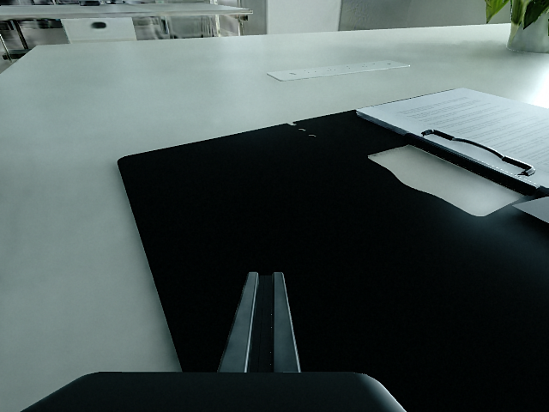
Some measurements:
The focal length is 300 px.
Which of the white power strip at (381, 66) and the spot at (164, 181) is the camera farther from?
The white power strip at (381, 66)
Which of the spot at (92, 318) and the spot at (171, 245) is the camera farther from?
The spot at (171, 245)
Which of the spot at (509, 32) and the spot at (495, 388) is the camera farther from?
The spot at (509, 32)
